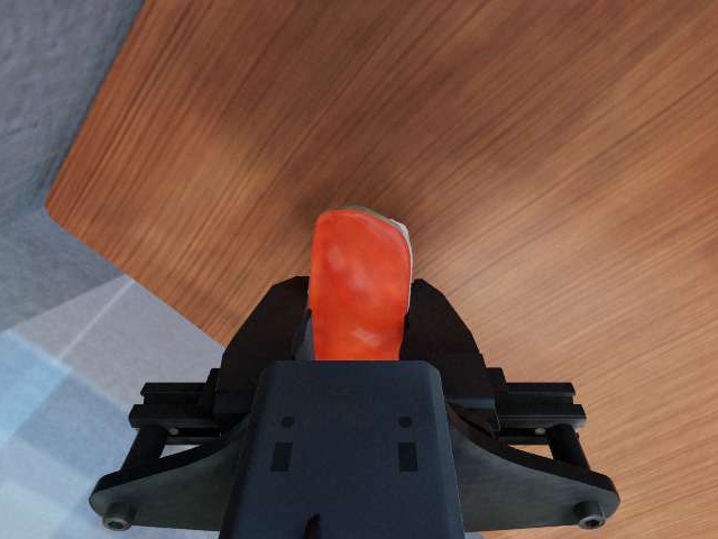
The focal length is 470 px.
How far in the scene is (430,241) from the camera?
0.543ft

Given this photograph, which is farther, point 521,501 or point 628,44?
point 628,44

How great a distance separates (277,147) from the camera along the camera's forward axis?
0.516 feet

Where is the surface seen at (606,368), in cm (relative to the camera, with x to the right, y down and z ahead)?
(9.6, 3.9, 18.1)

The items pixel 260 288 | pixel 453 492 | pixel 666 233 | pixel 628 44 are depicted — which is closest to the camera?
pixel 453 492

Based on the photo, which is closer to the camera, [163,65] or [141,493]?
[141,493]

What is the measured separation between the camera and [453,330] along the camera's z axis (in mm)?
117

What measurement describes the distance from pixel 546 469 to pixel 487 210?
9.1cm

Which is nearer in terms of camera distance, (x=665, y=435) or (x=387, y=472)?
(x=387, y=472)

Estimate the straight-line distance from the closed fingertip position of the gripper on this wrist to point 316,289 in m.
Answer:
0.024

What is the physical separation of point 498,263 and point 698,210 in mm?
62

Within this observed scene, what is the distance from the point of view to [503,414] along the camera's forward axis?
0.103 meters

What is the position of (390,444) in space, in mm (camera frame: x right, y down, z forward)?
(4, 23, 62)

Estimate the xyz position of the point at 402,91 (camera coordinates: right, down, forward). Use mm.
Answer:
(13, -53, 141)

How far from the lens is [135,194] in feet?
0.579

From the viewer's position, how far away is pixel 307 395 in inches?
2.74

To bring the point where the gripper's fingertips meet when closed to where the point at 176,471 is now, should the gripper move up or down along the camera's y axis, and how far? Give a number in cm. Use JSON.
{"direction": "down", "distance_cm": 2.6}

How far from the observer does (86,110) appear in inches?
6.70

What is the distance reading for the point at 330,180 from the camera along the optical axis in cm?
16.0

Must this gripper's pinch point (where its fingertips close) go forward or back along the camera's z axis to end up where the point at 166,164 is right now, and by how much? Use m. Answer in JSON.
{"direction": "forward", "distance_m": 0.021}

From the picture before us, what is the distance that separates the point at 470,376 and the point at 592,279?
8.5cm

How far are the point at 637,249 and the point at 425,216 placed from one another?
7.1cm

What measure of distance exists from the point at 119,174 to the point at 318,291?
0.097m

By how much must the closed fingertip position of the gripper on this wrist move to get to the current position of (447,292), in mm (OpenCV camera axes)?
(32, -2, 29)

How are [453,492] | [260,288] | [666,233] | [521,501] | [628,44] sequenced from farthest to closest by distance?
[260,288]
[666,233]
[628,44]
[521,501]
[453,492]

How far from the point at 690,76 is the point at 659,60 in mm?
10

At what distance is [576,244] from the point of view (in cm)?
15.7
